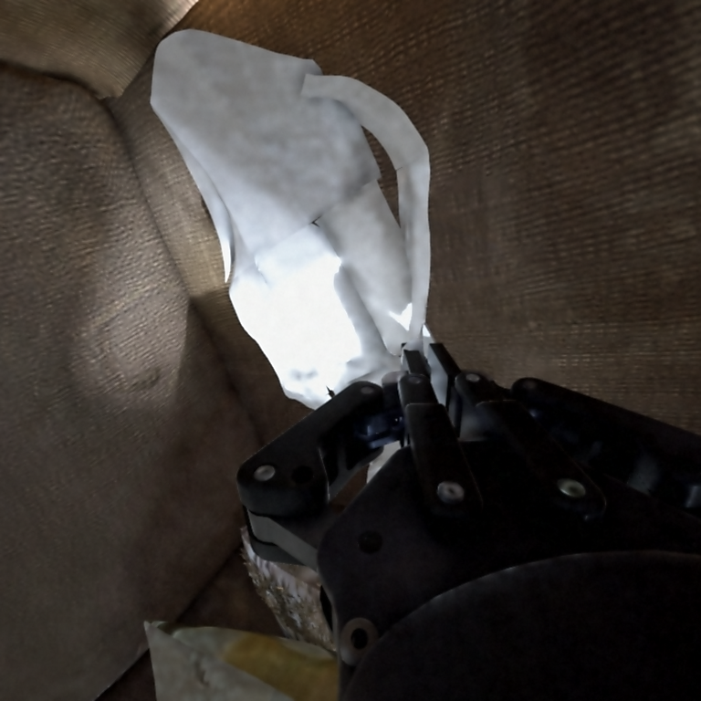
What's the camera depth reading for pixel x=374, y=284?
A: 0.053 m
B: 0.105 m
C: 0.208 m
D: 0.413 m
C: 0.208 m
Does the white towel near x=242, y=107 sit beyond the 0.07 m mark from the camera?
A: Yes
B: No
A: Yes
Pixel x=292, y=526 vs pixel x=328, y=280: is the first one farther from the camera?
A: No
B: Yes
A: No
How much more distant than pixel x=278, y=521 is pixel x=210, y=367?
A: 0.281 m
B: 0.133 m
A: 0.281 m
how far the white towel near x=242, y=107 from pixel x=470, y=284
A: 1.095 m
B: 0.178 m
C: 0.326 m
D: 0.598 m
B: 0.178 m
